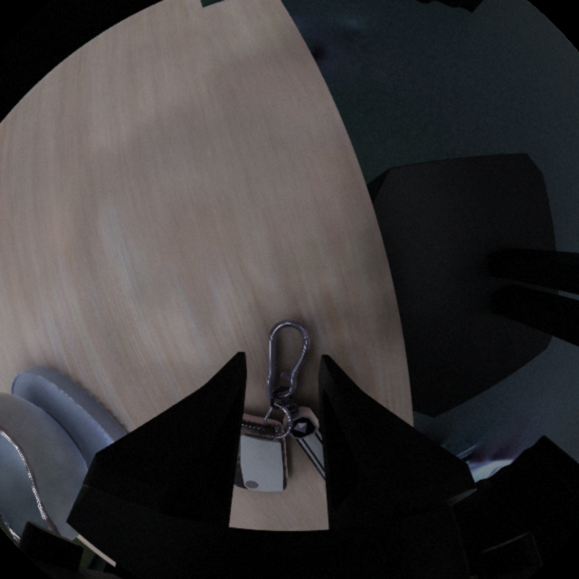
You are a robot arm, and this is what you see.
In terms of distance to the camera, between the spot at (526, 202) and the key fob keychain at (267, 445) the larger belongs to the spot at (526, 202).
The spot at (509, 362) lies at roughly 52 cm from the camera.
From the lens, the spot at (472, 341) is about 50 cm away.
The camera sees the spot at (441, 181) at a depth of 44 cm.
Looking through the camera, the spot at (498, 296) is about 46 cm away.
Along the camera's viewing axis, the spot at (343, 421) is 7 cm out.
